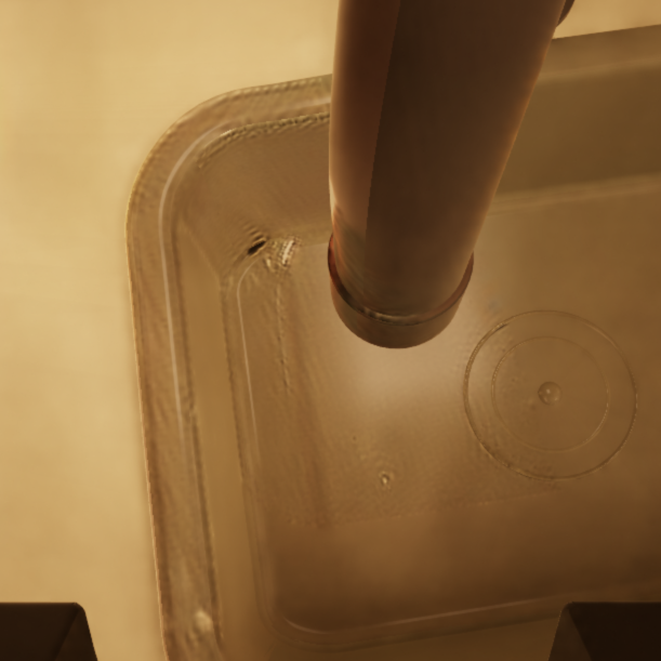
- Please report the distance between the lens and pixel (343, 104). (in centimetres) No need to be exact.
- roughly 8 cm
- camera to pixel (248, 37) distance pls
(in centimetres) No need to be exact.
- roughly 24 cm
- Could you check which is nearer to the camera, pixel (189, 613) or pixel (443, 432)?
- pixel (189, 613)
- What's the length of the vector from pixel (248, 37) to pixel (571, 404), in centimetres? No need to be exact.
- roughly 16 cm
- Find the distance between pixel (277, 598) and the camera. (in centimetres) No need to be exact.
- roughly 25 cm
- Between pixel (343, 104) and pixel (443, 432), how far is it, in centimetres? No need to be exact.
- roughly 20 cm
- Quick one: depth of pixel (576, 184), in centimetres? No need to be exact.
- roughly 28 cm
